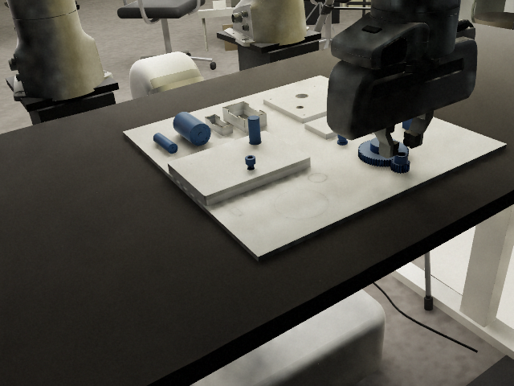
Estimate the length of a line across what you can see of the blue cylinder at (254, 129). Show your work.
Physical size: about 3.9 cm
Edges: (253, 114), (255, 144)
Size in pixels = sqrt((255 - 253)^2 + (144 - 114)^2) = 30 px
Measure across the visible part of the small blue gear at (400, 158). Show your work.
Physical size: about 2.7 cm
Edges: (399, 172), (401, 151)
Size in pixels = sqrt((401 - 399)^2 + (172 - 151)^2) = 21 px
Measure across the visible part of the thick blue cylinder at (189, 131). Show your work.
Physical size: about 3.2 cm
Edges: (185, 138), (198, 119)
Size in pixels = sqrt((198 - 185)^2 + (138 - 119)^2) = 23 px
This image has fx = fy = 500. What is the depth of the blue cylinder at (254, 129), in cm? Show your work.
Distance = focal length * physical size / size in pixels = 500 * 3.9 / 30 = 65.0 cm
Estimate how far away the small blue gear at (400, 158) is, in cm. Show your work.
Distance = focal length * physical size / size in pixels = 500 * 2.7 / 21 = 64.3 cm
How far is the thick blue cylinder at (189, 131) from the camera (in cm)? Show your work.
Distance = focal length * physical size / size in pixels = 500 * 3.2 / 23 = 69.6 cm
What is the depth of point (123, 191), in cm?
62.4
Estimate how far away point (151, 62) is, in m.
1.044
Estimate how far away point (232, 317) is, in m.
0.428
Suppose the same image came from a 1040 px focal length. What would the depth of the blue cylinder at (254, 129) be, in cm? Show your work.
Distance = focal length * physical size / size in pixels = 1040 * 3.9 / 30 = 135.2 cm
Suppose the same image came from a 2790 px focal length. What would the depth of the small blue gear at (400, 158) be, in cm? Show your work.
Distance = focal length * physical size / size in pixels = 2790 * 2.7 / 21 = 358.7 cm
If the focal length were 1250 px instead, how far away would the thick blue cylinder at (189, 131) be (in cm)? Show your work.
Distance = focal length * physical size / size in pixels = 1250 * 3.2 / 23 = 173.9 cm
